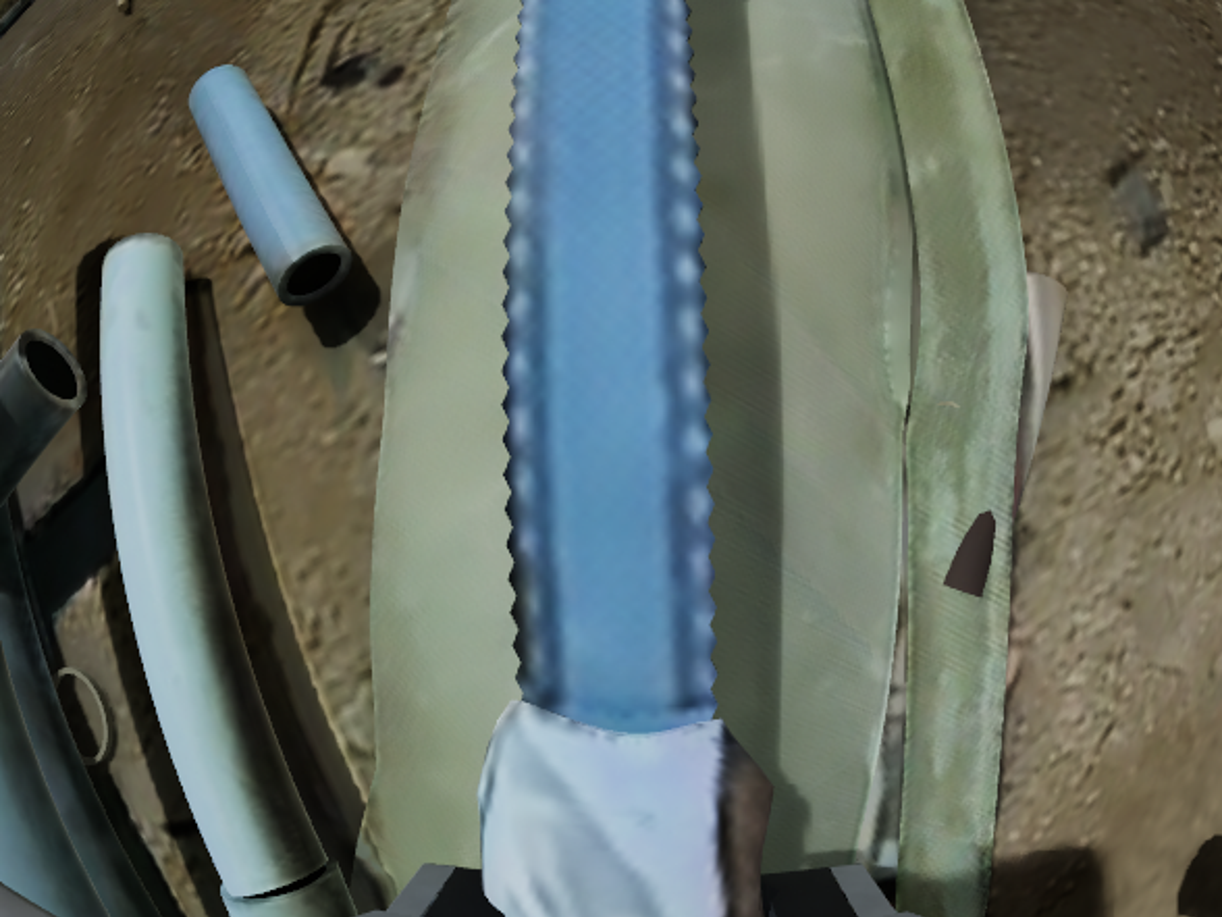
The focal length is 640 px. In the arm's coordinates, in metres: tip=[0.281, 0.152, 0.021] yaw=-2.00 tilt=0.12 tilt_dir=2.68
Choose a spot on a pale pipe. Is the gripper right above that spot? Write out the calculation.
Pale pipe: at (167, 537)
Where the gripper would land: (647, 781)
Error right in the picture ≈ -0.117 m
Error up in the picture ≈ 0.049 m
Picture right, in the arm's axes = (cos(yaw), sin(yaw)) = (cos(-2.00), sin(-2.00)) = (-0.416, -0.909)
Picture up, in the arm's axes = (-sin(yaw), cos(yaw)) = (0.909, -0.416)
Move = error right * picture right + error up * picture up = -0.117 * (-0.416, -0.909) + 0.049 * (0.909, -0.416) = (0.093, 0.086) m
Target = tip + move = (0.281, 0.152) + (0.093, 0.086) = (0.374, 0.238) m
Length of the move = sqrt(0.093^2 + 0.086^2) = 0.127 m
Lined up (within 0.02 m)? 0.127 >= 0.02, so no
